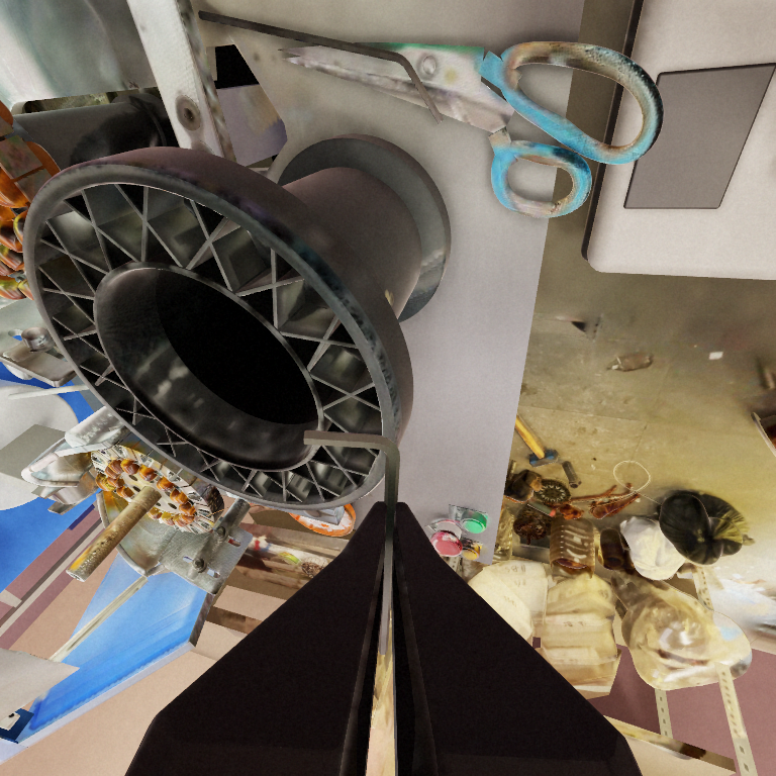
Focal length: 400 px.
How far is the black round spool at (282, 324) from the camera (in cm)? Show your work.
True size ≈ 20.6 cm
Edges: (54, 340), (412, 316)
Apparent size = sqrt((412 - 54)^2 + (340 - 316)^2) = 359 px
Distance = focal length * true size / apparent size = 400 * 20.6 / 359 = 23.0 cm
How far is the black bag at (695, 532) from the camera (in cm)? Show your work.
True size ≈ 15.9 cm
Edges: (680, 554), (708, 516)
Apparent size = sqrt((708 - 680)^2 + (554 - 516)^2) = 47 px
Distance = focal length * true size / apparent size = 400 * 15.9 / 47 = 135.3 cm
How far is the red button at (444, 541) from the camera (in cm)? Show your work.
True size ≈ 3.7 cm
Edges: (437, 532), (456, 556)
Apparent size = sqrt((456 - 437)^2 + (556 - 532)^2) = 31 px
Distance = focal length * true size / apparent size = 400 * 3.7 / 31 = 47.7 cm
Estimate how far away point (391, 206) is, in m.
0.226
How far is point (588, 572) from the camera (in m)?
1.541
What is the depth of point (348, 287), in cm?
11.9
